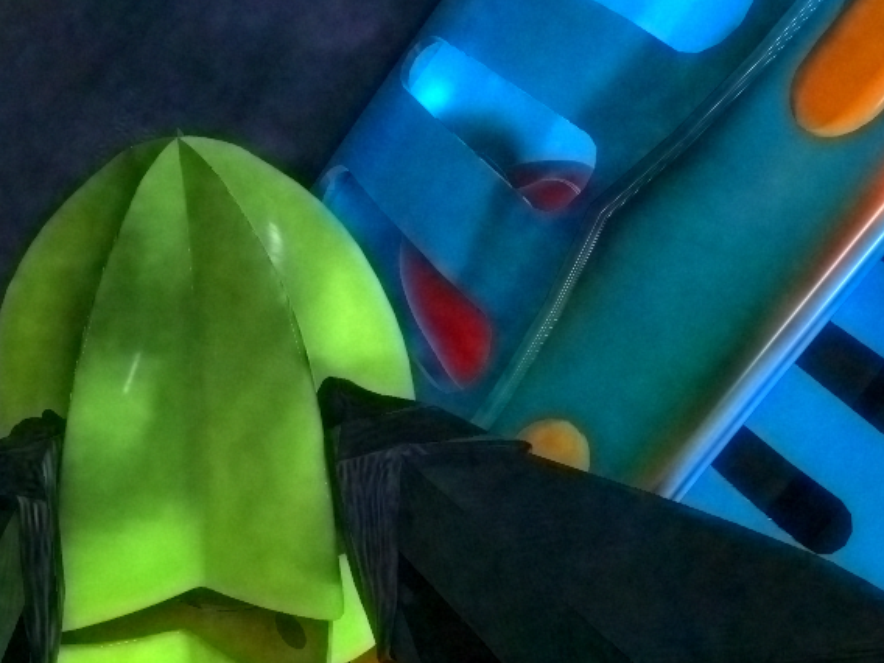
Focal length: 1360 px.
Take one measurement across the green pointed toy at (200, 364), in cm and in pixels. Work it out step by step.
Actual size ≈ 4.8 cm
Opposite edges: (191, 137), (209, 588)
Size in pixels = √((209 − 191)² + (588 − 137)²) = 451 px
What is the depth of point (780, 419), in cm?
33.1
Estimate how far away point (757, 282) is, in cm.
16.6
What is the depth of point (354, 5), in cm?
26.9
